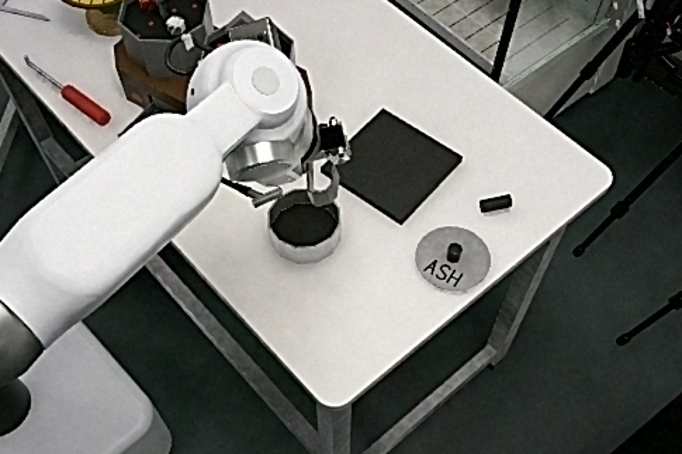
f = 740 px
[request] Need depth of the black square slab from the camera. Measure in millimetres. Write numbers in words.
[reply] One thousand one hundred forty-three millimetres.
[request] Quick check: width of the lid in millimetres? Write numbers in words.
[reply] One hundred ten millimetres.
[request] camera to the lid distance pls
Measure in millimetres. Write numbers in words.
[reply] One thousand sixty-nine millimetres.
